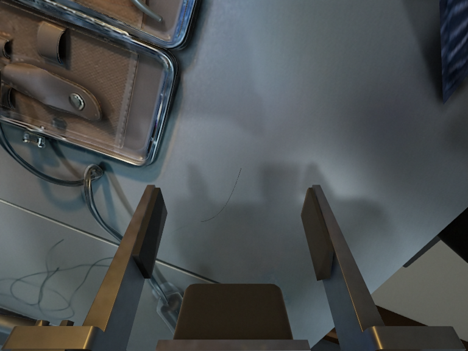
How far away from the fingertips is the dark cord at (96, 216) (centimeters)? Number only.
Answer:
10.7
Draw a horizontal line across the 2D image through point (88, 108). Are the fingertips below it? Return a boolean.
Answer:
true
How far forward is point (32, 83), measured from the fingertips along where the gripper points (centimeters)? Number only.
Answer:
5.9
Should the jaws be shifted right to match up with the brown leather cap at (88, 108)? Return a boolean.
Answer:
false
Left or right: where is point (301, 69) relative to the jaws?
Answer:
right
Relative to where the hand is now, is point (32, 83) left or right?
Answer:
left
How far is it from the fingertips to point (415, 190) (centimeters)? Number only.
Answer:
16.5
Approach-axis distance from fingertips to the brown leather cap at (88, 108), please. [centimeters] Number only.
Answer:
5.2
